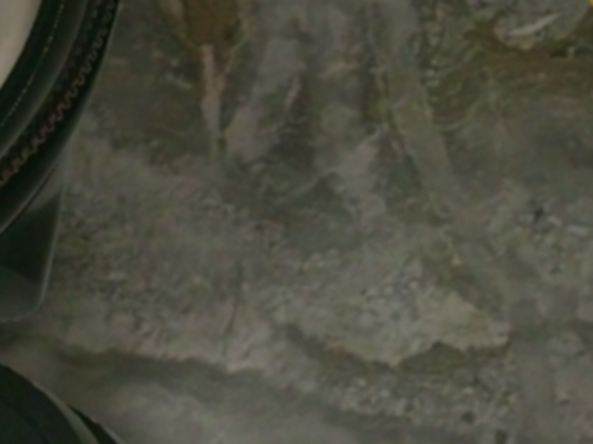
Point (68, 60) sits 19.0 cm from the camera.
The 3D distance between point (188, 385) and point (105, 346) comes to 1.6 cm.
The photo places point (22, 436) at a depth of 23.0 cm.
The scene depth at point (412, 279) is 29.7 cm.
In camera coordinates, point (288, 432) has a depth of 28.7 cm.
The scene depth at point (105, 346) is 28.9 cm.
